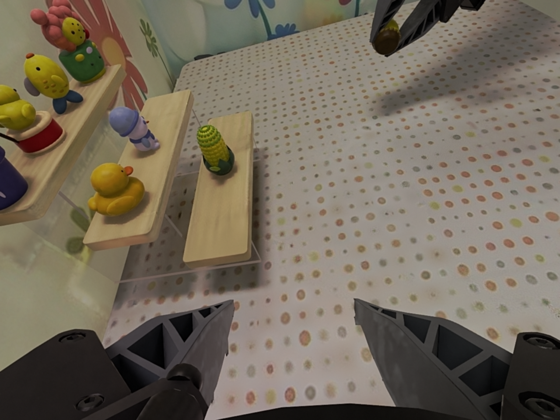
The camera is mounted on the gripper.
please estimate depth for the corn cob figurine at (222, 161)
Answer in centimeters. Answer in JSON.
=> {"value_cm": 27.9}
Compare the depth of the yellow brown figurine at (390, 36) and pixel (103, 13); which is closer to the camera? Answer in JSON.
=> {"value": "yellow brown figurine at (390, 36)"}
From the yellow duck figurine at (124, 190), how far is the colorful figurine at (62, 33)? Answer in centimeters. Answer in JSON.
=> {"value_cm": 17.0}
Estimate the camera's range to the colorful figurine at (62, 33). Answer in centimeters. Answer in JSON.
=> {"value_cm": 26.7}
